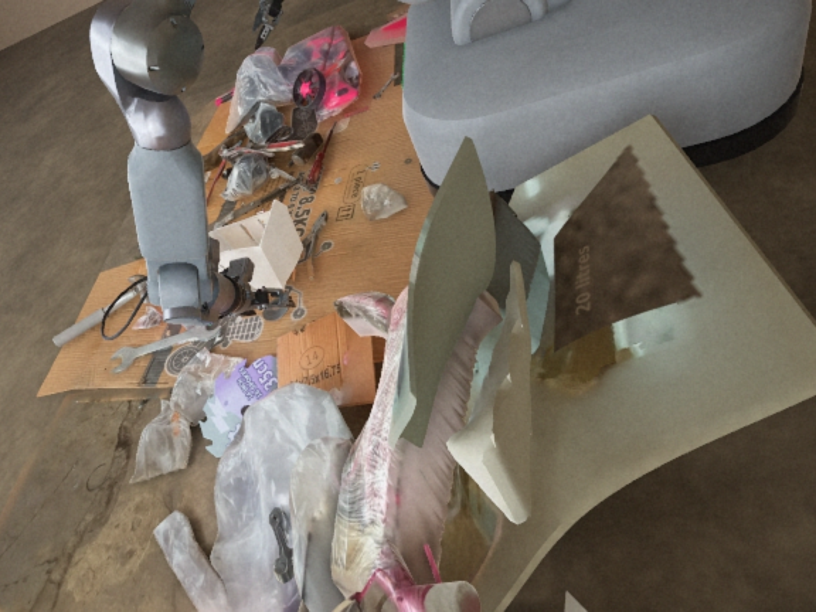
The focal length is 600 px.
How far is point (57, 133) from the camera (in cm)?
240.0
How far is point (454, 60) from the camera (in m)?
0.997
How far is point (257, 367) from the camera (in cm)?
110.6
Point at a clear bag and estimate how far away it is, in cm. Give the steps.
Pixel: (391, 201)
Edge pixels: (361, 205), (402, 195)
Size in the image = sqrt((402 - 361)^2 + (205 - 195)^2) = 42 px
True size ≈ 9.3 cm
Depth = focal length * true size / size in the image = 600 * 9.3 / 42 = 132.9 cm
